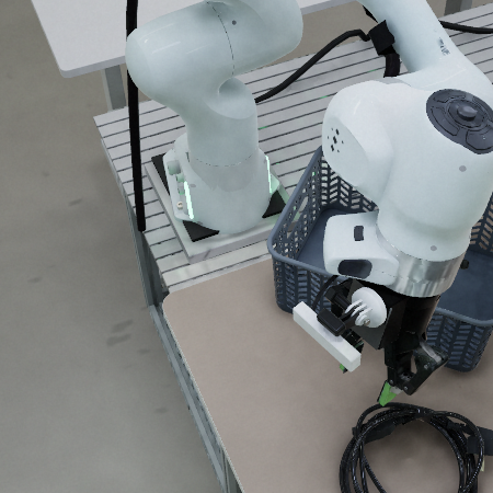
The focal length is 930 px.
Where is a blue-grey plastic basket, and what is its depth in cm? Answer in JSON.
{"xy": [480, 307], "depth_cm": 127.6}
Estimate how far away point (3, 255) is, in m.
2.50
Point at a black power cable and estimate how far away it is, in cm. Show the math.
Location: (481, 445)
Endpoints: (351, 455), (475, 479)
Apparent size = √((475 − 351)² + (479 − 455)²) = 126 px
Actual size ≈ 14.4 cm
Distance = focal length × actual size ÷ apparent size = 930 × 14.4 ÷ 126 = 106.3 cm
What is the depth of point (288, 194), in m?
1.61
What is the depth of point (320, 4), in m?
1.84
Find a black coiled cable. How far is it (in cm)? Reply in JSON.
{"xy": [345, 486], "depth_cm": 112.1}
